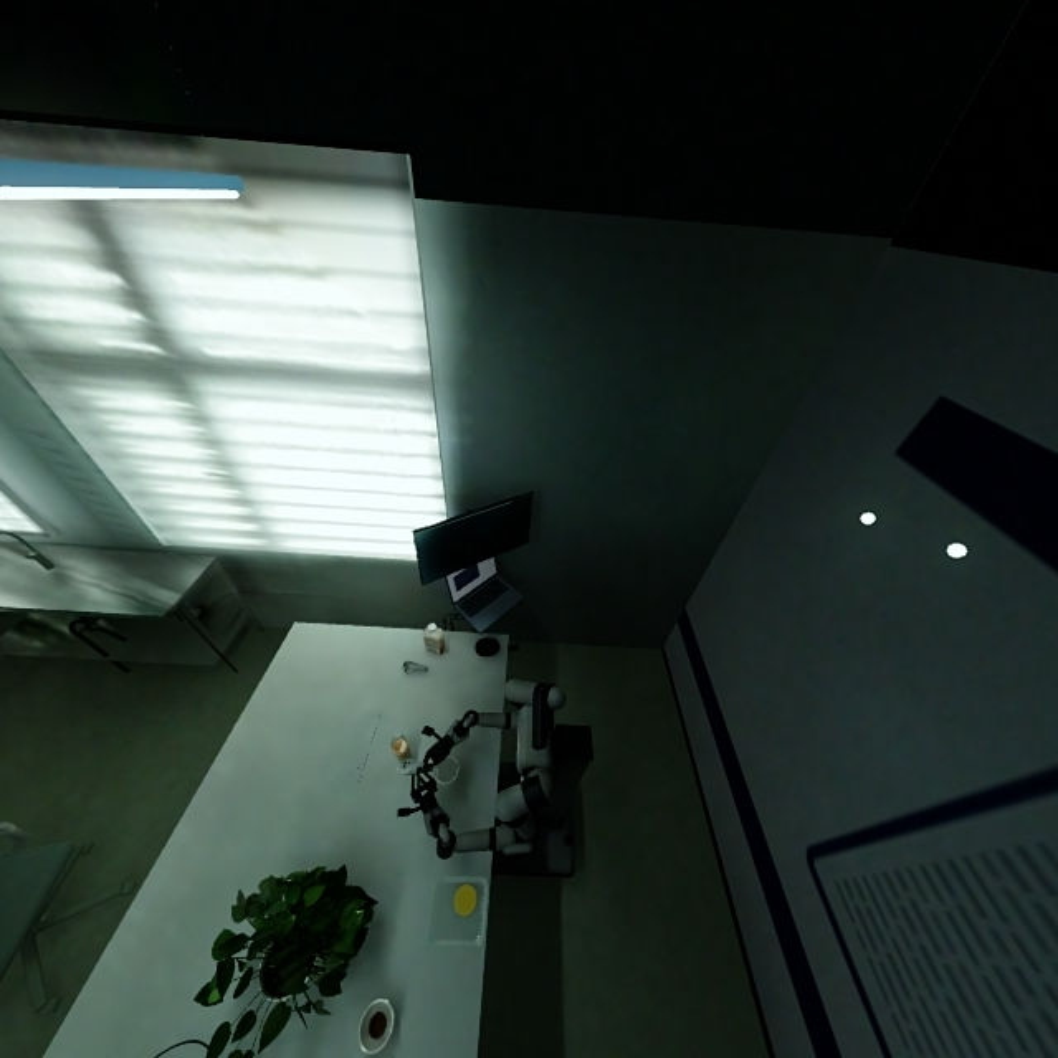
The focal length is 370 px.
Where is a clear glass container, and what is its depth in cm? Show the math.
Location: (463, 921)
Opposite edges: (431, 909), (485, 913)
Apparent size = √((485 - 431)² + (913 - 909)²) = 54 px
Real size ≈ 18.9 cm
Distance = focal length × real size / apparent size = 370 × 18.9 / 54 = 129.5 cm
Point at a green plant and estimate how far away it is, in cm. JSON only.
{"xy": [349, 908], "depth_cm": 112.8}
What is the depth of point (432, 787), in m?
1.376
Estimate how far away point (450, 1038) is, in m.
1.111
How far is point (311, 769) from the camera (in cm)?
159.4
